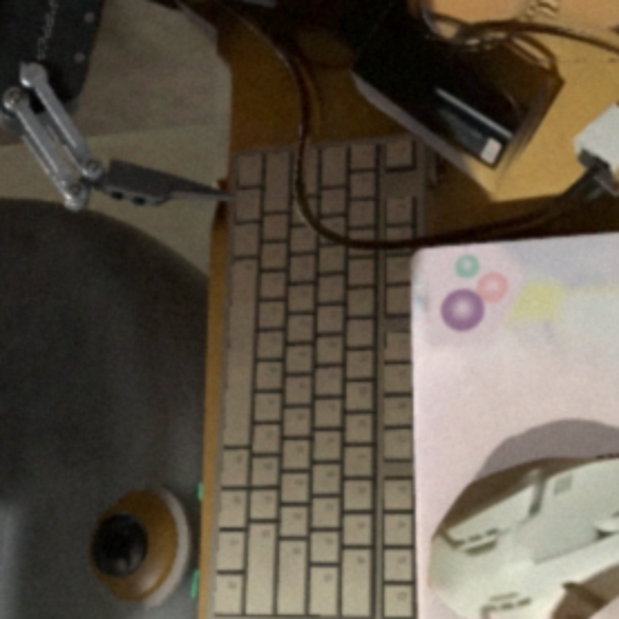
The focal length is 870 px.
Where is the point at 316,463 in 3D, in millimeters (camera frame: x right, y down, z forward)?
(5, 92, 530)

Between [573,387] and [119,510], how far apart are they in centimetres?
33.8

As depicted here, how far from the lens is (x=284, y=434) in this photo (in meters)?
0.534

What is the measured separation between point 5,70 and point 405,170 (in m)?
0.248

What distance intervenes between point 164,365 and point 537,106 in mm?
330

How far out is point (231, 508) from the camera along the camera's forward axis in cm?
53.5

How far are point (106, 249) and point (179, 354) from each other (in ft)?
0.355

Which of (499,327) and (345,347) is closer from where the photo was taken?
(499,327)

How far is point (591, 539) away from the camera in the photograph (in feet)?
1.339

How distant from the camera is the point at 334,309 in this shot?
1.779 feet

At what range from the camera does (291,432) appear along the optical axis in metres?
0.533

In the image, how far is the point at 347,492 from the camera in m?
0.513

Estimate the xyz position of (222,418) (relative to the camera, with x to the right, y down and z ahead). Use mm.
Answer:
(-52, 68, 557)

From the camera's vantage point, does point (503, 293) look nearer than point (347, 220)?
Yes

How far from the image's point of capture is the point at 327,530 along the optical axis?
0.518 metres

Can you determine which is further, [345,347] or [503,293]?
[345,347]

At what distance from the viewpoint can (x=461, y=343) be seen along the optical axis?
0.490 m
